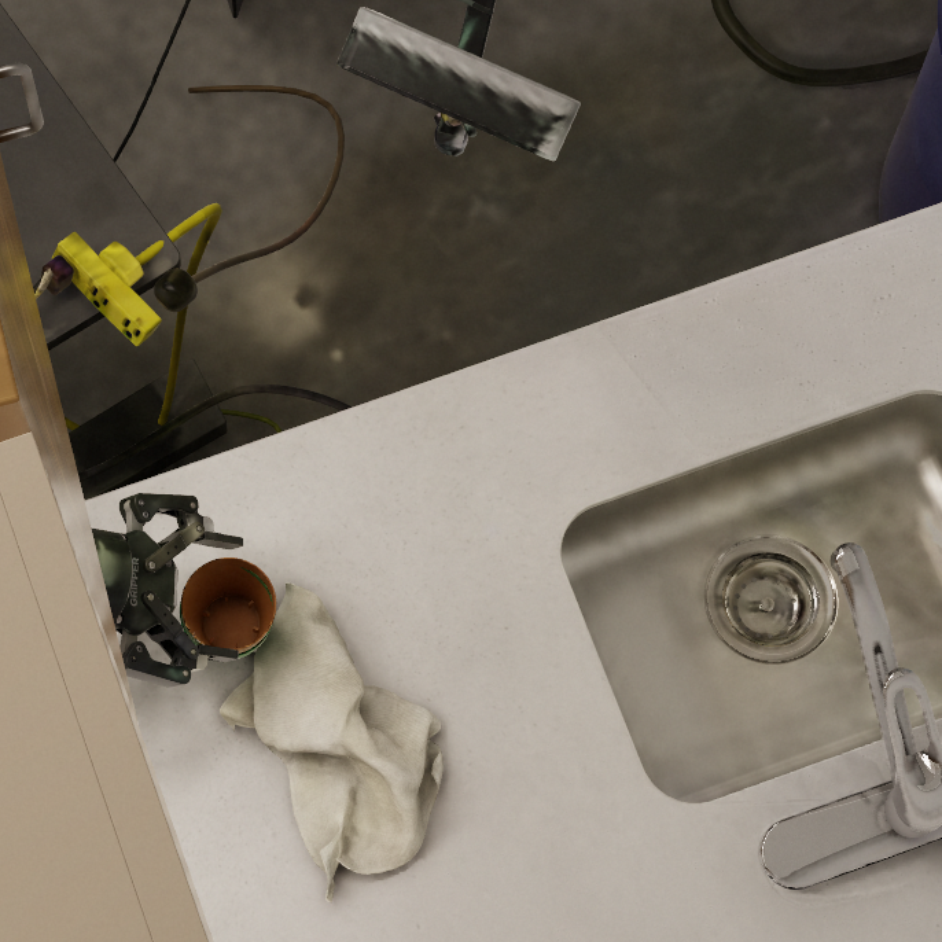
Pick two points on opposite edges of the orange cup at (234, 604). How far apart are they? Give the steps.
Physical size ≈ 7.7 cm
Edges: (182, 592), (275, 614)
Size in pixels = √((275 - 182)² + (614 - 592)²) = 96 px
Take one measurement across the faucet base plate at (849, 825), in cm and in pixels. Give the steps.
Physical size ≈ 5.8 cm
Edges: (835, 800), (860, 868)
Size in pixels = √((860 - 835)² + (868 - 800)²) = 72 px
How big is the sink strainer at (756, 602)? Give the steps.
Physical size ≈ 8.0 cm
Edges: (725, 602), (814, 602)
Size in pixels = 814 - 725 = 89 px
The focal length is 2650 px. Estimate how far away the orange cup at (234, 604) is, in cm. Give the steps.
Depth = focal length × physical size / size in pixels = 2650 × 7.7 / 96 = 212.6 cm
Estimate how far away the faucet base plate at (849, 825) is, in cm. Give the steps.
Depth = focal length × physical size / size in pixels = 2650 × 5.8 / 72 = 213.5 cm
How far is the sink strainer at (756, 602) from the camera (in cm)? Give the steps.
Depth = focal length × physical size / size in pixels = 2650 × 8.0 / 89 = 238.2 cm
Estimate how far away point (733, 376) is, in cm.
227.1
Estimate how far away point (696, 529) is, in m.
2.385
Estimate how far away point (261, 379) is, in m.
3.182
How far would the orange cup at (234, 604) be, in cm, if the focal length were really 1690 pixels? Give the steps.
Depth = focal length × physical size / size in pixels = 1690 × 7.7 / 96 = 135.6 cm
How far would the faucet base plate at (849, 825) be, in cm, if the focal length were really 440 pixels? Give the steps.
Depth = focal length × physical size / size in pixels = 440 × 5.8 / 72 = 35.4 cm
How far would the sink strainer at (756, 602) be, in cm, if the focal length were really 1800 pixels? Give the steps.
Depth = focal length × physical size / size in pixels = 1800 × 8.0 / 89 = 161.8 cm
